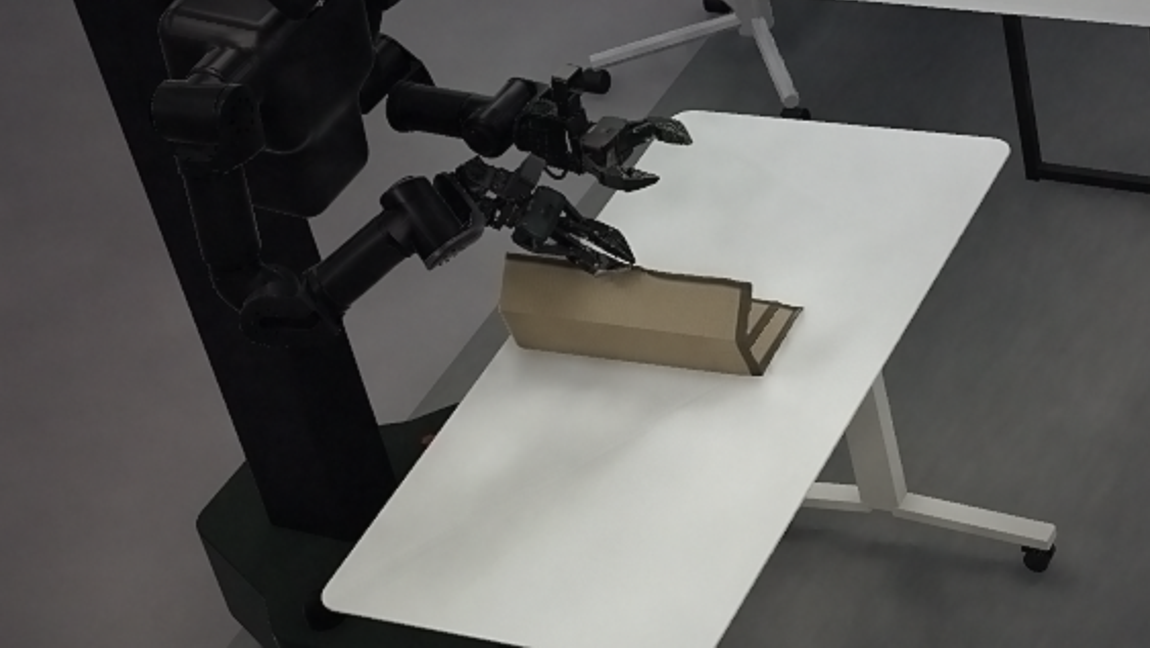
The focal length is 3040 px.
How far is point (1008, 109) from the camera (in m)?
6.187
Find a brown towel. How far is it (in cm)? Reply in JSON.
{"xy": [621, 313], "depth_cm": 438.3}
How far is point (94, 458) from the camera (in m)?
5.850
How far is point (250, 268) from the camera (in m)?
4.311
